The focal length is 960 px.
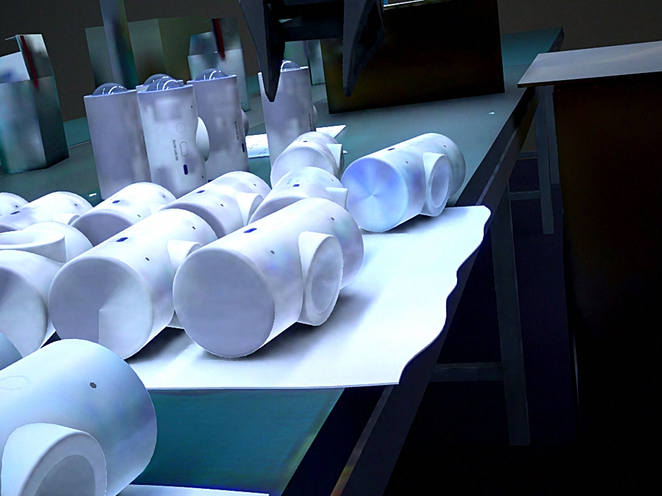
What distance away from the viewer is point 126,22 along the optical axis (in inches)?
67.69

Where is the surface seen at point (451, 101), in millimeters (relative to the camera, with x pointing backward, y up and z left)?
(-1438, 220, -181)

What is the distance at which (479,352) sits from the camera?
2.51m

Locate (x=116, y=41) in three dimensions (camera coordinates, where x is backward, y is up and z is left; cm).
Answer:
(-170.7, 36.9, 38.1)

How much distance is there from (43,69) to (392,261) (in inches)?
35.26

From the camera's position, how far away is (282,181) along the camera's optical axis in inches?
21.47

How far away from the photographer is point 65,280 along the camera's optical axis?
1.325 ft

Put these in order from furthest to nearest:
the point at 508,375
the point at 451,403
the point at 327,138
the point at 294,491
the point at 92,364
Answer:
the point at 451,403
the point at 508,375
the point at 327,138
the point at 294,491
the point at 92,364

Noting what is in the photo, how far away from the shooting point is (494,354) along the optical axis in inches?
97.56

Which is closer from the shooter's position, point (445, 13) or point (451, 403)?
point (445, 13)

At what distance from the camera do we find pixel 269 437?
1.043ft

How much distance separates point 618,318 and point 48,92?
0.80 meters

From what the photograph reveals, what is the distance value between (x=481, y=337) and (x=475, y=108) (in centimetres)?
140.9

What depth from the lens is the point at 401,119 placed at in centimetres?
127.2

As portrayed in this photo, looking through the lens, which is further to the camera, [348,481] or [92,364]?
[348,481]

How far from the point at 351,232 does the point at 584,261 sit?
79.5cm

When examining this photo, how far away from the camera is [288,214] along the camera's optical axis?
43.6 centimetres
